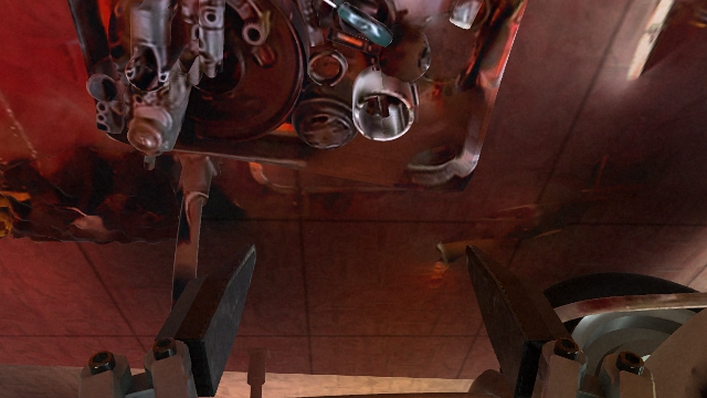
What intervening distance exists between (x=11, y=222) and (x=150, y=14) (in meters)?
0.341

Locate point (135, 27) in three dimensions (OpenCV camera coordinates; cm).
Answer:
(-14.9, -11.7, 29.9)

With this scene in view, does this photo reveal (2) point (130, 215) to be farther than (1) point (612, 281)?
No

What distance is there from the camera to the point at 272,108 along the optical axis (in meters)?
0.404

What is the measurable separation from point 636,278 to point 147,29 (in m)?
0.633

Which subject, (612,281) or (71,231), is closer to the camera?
(71,231)

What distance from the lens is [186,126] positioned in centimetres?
40.6

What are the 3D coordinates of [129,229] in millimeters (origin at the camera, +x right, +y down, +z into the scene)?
(-246, 33, 483)

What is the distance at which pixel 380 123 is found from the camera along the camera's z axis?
0.408m

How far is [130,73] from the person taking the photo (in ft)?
0.986

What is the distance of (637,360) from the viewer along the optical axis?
99mm

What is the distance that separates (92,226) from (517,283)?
0.478m

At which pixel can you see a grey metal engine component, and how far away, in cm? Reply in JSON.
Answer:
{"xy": [152, 28], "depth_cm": 29.9}

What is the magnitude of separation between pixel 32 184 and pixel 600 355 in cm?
67.1

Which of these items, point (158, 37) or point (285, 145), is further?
point (285, 145)

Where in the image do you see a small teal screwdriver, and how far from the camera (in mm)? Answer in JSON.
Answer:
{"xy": [377, 33], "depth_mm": 329}

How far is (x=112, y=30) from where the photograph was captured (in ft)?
1.098

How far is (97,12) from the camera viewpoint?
34.8 centimetres

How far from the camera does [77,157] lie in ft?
1.443
